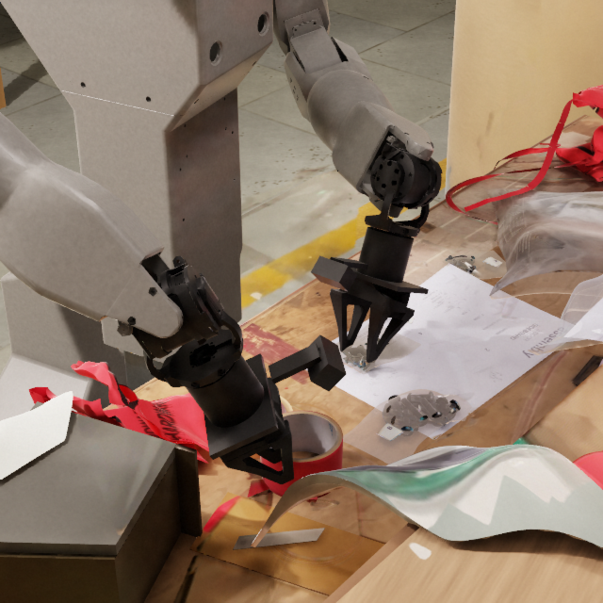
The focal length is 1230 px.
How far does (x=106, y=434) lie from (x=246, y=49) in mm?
627

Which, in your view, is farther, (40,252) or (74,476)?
(74,476)

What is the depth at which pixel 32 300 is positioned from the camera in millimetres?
1970

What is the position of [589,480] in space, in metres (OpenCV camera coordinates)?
(0.243, 0.151, 1.041)

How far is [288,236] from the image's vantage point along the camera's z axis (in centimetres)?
335.9

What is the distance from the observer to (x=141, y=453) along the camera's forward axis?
117.9 cm

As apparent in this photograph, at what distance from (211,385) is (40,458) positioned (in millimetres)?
217

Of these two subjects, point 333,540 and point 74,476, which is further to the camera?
point 333,540

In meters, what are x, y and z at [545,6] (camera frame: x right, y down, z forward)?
(0.479, -0.579, 2.414)

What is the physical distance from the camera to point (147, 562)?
116.1 cm

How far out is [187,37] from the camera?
1517 mm

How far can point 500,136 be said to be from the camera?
262.1cm

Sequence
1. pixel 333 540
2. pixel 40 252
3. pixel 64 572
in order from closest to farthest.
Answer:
pixel 40 252 < pixel 64 572 < pixel 333 540

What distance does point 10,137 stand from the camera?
1.021 m

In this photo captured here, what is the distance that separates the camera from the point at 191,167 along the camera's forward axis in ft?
5.521

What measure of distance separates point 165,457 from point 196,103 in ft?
1.908

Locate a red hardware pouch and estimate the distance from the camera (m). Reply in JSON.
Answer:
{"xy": [189, 423], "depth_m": 1.363}

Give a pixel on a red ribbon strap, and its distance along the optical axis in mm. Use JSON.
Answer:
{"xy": [537, 180], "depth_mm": 1839}

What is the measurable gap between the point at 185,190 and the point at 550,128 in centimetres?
110.0
